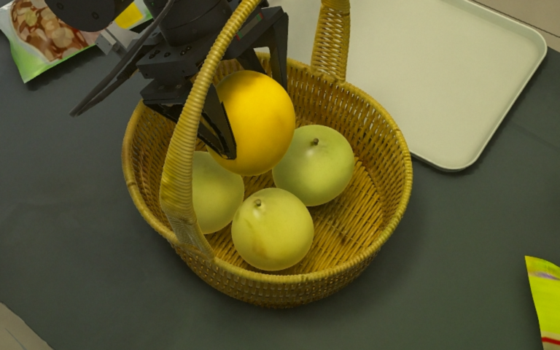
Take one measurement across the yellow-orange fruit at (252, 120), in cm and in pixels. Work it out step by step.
Physical size ~ 8.6 cm
Opposite edges: (243, 175), (261, 72)
Size in the image = sqrt((261 - 243)**2 + (175 - 72)**2) = 105 px
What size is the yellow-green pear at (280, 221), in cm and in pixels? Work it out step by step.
Physical size ~ 7.3 cm
Opposite edges: (243, 259), (301, 201)
Size in the image = sqrt((301 - 243)**2 + (259 - 201)**2) = 82 px
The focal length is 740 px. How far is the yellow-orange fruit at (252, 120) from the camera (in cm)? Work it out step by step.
Depth = focal length * physical size / size in the image = 740 * 8.6 / 105 = 60.6 cm
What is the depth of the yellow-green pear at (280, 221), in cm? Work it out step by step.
Depth = focal length * physical size / size in the image = 740 * 7.3 / 82 = 65.9 cm
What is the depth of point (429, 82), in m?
0.799
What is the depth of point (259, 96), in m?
0.594
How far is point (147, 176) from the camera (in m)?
0.697
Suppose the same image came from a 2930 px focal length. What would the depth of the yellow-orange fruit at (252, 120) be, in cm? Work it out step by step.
Depth = focal length * physical size / size in the image = 2930 * 8.6 / 105 = 240.0 cm
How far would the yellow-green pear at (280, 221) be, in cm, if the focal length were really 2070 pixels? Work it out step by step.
Depth = focal length * physical size / size in the image = 2070 * 7.3 / 82 = 184.3 cm
